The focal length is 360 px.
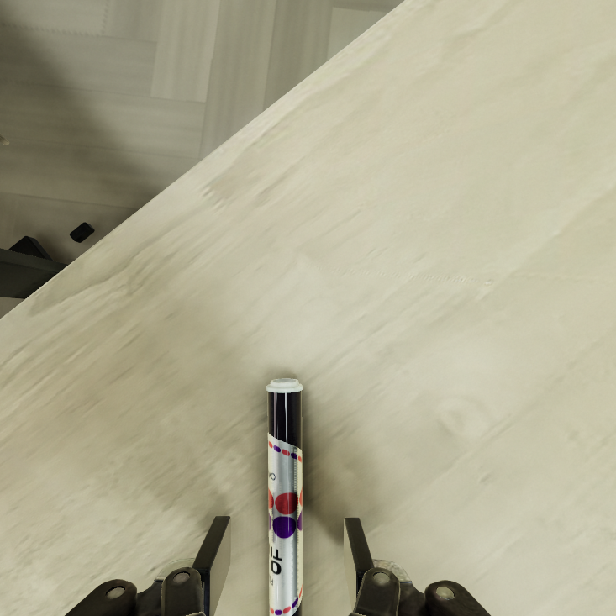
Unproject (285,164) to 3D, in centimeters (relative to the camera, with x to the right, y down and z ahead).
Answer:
(-1.1, -7.1, 17.7)

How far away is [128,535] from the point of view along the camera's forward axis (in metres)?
0.17

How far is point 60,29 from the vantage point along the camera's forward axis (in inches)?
35.40

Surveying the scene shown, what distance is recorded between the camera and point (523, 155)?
178 millimetres

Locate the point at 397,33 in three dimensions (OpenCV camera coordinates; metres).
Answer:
(0.045, -0.137, 0.181)

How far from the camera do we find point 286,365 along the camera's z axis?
0.566 ft

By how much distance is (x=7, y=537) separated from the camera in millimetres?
167

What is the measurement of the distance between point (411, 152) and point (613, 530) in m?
0.20

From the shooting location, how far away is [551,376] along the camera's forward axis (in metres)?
0.17

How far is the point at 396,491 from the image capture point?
0.558 feet

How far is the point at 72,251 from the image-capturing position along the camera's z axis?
0.87 m

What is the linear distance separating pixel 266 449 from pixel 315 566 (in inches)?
2.31

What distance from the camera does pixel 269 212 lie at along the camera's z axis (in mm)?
176

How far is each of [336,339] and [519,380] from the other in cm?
9.0

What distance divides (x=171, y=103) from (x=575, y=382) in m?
1.01

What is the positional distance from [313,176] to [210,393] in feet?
0.38

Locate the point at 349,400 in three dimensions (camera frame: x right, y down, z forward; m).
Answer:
(0.019, 0.044, 0.172)

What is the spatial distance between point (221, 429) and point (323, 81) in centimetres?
17.7
